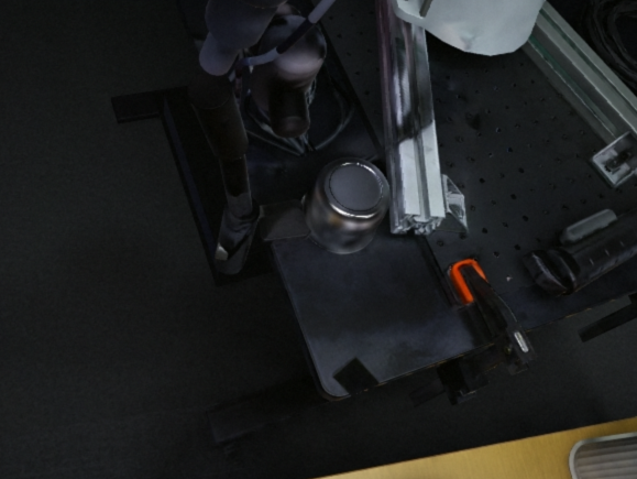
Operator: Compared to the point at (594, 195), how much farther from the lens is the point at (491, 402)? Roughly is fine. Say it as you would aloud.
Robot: seventy-nine centimetres
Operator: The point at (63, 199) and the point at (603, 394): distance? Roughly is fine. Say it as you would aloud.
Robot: one hundred thirty-seven centimetres
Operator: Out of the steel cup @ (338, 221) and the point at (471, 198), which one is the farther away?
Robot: the point at (471, 198)
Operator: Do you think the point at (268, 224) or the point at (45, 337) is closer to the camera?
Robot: the point at (268, 224)
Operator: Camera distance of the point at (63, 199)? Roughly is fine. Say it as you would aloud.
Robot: one hundred forty centimetres
